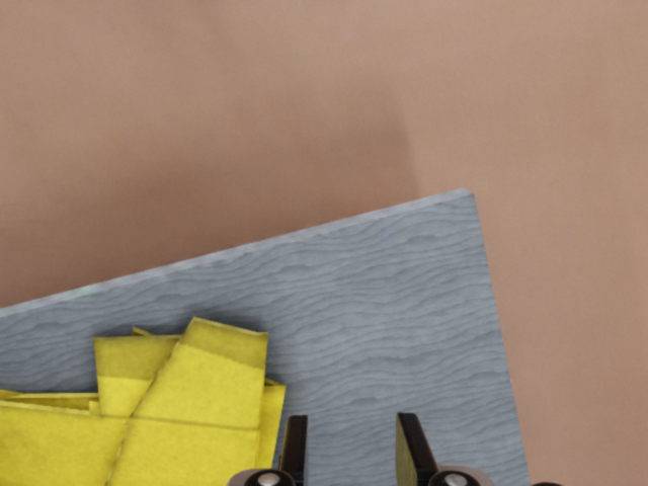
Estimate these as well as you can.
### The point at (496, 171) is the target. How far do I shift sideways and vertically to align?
Right by 10.3 centimeters and up by 8.8 centimeters.

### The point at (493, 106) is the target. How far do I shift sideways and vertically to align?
Right by 9.8 centimeters and up by 12.8 centimeters.

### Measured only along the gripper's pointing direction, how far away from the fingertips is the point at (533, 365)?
20.8 centimeters.

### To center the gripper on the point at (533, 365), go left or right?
Right.

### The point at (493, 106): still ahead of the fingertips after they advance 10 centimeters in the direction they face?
Yep.

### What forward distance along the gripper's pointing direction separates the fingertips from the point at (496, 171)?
18.8 centimeters.

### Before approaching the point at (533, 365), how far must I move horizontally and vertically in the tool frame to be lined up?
Right by 14.0 centimeters and down by 4.8 centimeters.

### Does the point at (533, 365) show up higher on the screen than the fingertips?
Yep.

